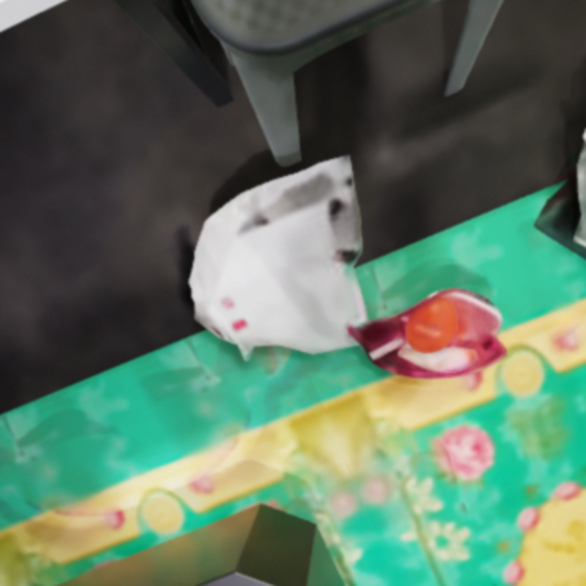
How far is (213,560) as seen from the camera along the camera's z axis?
0.777 metres

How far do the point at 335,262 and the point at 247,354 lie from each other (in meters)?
0.177

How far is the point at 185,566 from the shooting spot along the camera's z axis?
0.798 metres

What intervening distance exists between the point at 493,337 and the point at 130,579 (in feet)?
1.936

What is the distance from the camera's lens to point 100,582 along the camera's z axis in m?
0.886

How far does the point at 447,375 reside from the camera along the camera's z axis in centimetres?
87.2

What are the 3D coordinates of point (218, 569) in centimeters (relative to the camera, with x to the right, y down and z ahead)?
(-9.1, 33.2, 74.1)

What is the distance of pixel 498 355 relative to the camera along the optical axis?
2.830ft

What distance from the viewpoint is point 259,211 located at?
2.525ft

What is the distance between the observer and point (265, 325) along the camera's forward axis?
847 millimetres

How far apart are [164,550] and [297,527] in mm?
196

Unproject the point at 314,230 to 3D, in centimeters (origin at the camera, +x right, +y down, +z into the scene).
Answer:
(2.8, -7.0, 78.2)

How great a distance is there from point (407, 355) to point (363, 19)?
0.476 metres

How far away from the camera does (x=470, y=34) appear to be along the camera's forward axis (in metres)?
0.677
